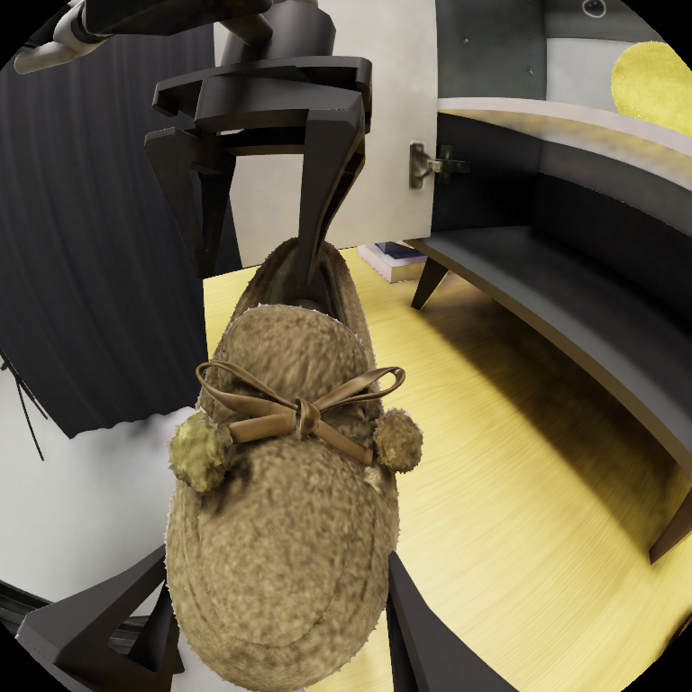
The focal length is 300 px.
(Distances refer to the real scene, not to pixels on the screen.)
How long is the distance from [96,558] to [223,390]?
1289mm

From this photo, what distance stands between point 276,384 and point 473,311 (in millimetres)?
467

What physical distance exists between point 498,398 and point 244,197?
14.66 inches

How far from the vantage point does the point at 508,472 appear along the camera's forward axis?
0.259 metres

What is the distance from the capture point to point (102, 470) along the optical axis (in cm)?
95.4

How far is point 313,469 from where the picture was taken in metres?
0.089

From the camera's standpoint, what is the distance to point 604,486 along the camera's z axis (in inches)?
8.77

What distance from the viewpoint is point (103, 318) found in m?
0.885

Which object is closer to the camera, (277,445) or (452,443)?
(277,445)

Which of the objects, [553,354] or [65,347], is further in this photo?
[65,347]

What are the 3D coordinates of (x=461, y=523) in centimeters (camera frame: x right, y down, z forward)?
(10.2, 15.6, 22.4)

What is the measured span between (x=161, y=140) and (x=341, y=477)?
15.4cm

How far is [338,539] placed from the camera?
0.262ft

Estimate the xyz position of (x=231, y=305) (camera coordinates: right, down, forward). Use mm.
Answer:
(-208, -74, 523)

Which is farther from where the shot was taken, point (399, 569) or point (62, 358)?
point (62, 358)

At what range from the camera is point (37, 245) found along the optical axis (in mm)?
619

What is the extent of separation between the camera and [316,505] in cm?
8.3
